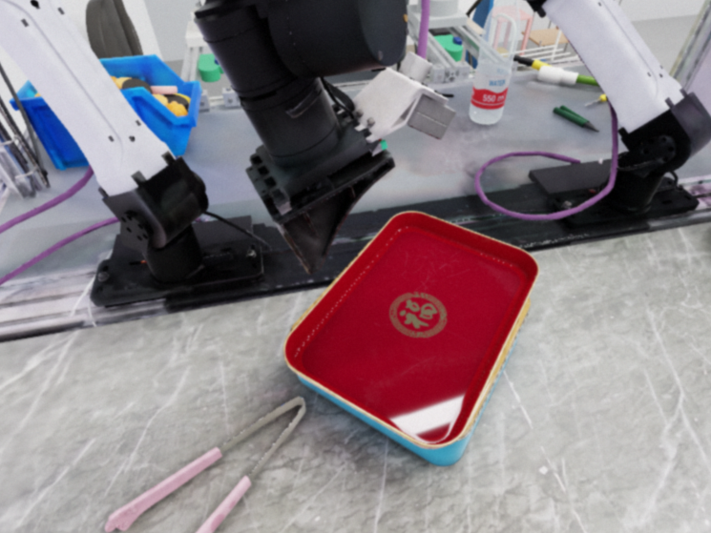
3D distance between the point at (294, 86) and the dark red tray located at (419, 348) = 245mm
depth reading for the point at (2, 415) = 442mm
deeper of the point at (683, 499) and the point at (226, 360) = the point at (226, 360)
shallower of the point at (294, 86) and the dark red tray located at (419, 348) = the point at (294, 86)
